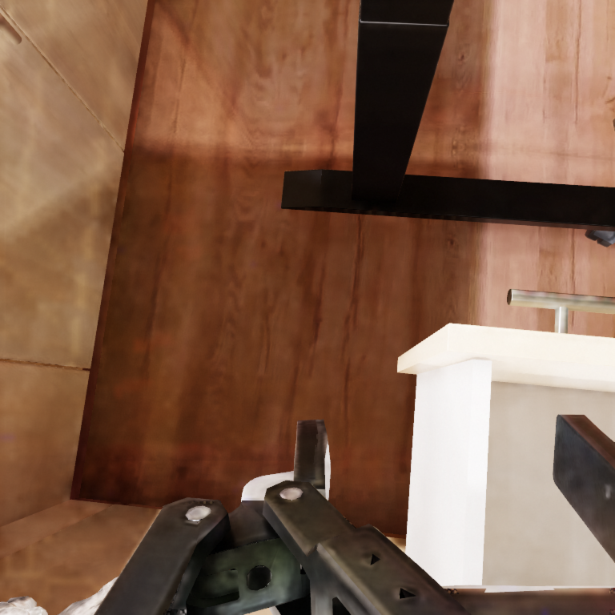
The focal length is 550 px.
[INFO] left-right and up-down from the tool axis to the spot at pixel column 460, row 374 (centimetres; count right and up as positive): +7, -6
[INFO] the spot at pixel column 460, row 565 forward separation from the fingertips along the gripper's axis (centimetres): 15
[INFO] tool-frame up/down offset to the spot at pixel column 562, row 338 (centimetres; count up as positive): -2
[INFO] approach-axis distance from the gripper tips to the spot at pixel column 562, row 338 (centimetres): 18
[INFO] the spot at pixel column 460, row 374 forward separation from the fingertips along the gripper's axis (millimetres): 226
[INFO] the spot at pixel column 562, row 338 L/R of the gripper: right
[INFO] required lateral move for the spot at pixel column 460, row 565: right
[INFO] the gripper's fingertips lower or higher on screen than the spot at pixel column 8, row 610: higher
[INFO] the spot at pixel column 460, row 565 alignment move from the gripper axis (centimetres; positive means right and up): +6, -16
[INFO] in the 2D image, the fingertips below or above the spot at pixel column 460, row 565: above
